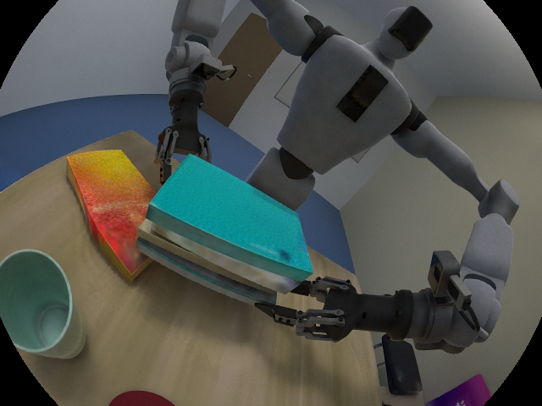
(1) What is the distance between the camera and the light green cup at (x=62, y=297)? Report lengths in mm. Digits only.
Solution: 109
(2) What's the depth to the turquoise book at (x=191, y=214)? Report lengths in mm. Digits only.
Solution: 180
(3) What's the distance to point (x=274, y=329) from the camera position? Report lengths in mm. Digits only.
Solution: 294
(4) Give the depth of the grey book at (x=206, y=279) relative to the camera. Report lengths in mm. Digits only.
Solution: 221
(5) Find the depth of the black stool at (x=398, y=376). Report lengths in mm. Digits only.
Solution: 612
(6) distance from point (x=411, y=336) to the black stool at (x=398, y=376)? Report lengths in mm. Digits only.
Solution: 987
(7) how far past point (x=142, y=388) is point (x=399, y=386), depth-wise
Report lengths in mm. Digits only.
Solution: 434
